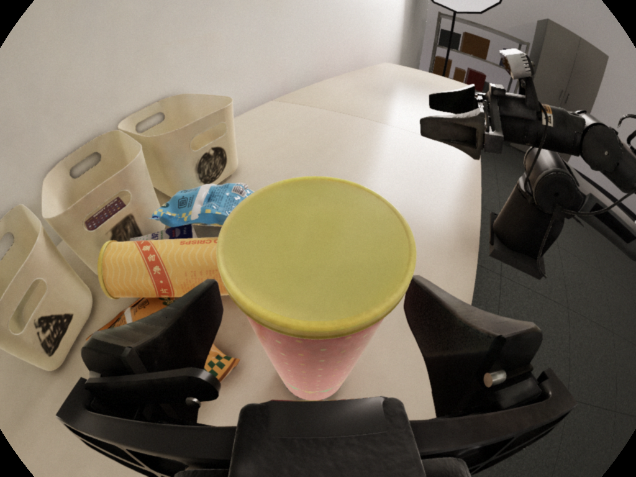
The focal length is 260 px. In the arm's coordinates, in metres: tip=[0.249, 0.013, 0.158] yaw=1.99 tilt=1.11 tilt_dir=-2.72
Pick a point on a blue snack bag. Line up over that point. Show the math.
Blue snack bag: at (212, 207)
Spot straight below the gripper: (312, 367)
Error right in the picture ≈ -0.116 m
Error up in the picture ≈ 0.161 m
Picture right, in the arm's axes = (cos(yaw), sin(yaw)) = (cos(1.99), sin(1.99)) = (-0.407, 0.913)
Picture up, in the arm's axes = (-sin(yaw), cos(yaw)) = (-0.913, -0.407)
Move = error right · picture right + error up · picture up = -0.116 · (-0.407, 0.913) + 0.161 · (-0.913, -0.407) = (-0.100, -0.171) m
Target = tip + move = (0.249, 0.013) + (-0.100, -0.171) = (0.149, -0.158) m
Length of the move = √((-0.100)² + (-0.171)²) = 0.198 m
Lined up to begin with (within 0.02 m)? 0.198 ≥ 0.02, so no
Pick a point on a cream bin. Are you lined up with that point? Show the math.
Cream bin: at (40, 271)
Spot straight below the gripper: (312, 367)
Error right in the picture ≈ -0.310 m
Error up in the picture ≈ 0.032 m
Picture right, in the arm's axes = (cos(yaw), sin(yaw)) = (cos(1.99), sin(1.99)) = (-0.407, 0.913)
Picture up, in the arm's axes = (-sin(yaw), cos(yaw)) = (-0.913, -0.407)
Move = error right · picture right + error up · picture up = -0.310 · (-0.407, 0.913) + 0.032 · (-0.913, -0.407) = (0.097, -0.296) m
Target = tip + move = (0.249, 0.013) + (0.097, -0.296) = (0.346, -0.283) m
Length of the move = √(0.097² + (-0.296)²) = 0.311 m
Lined up (within 0.02 m)? 0.311 ≥ 0.02, so no
